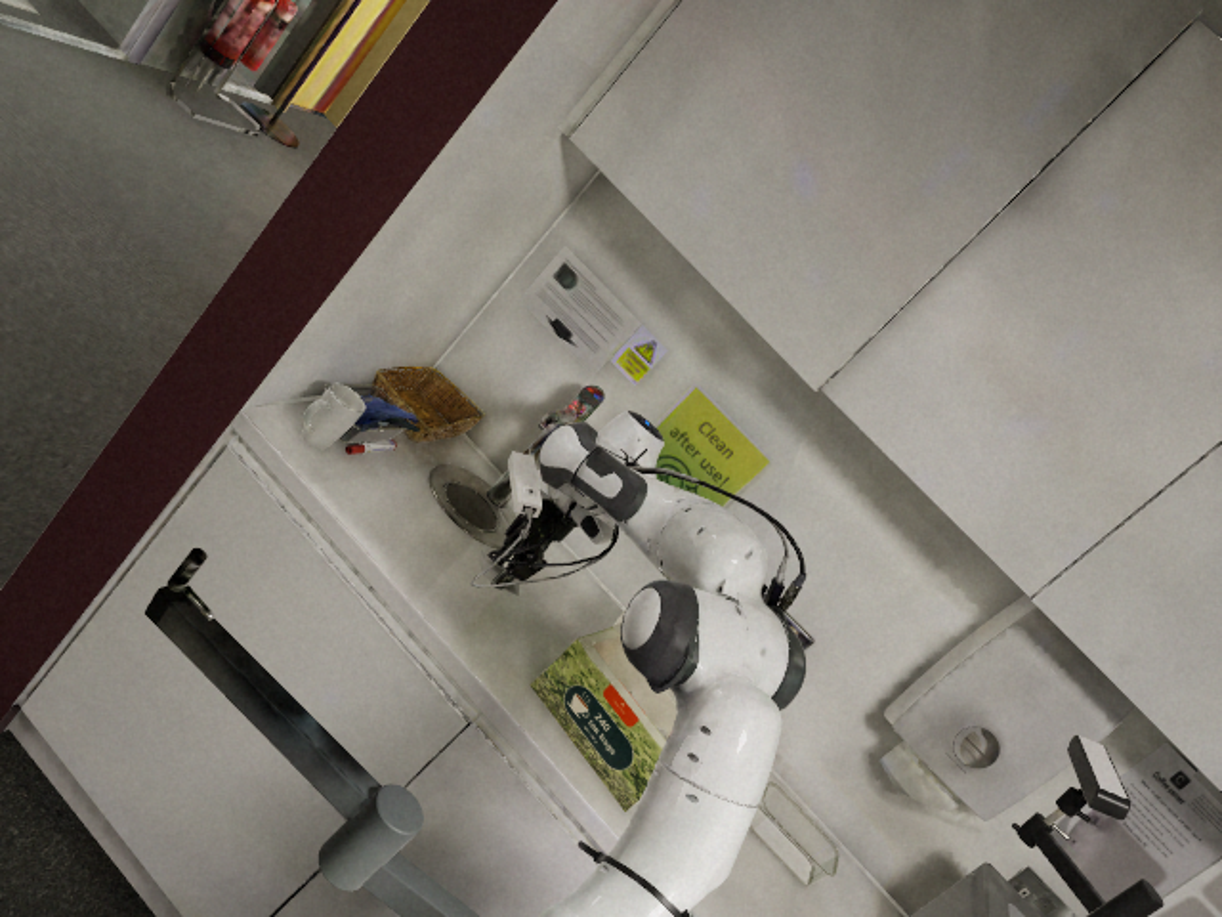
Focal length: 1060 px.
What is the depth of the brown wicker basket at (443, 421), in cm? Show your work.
Actual size ≈ 18.2 cm
Edges: (391, 370), (456, 435)
Size in pixels = √((456 − 391)² + (435 − 370)²) = 92 px
Depth = focal length × actual size / size in pixels = 1060 × 18.2 / 92 = 209.7 cm
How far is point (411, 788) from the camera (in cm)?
170.0
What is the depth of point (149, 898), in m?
1.995
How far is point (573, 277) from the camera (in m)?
2.111
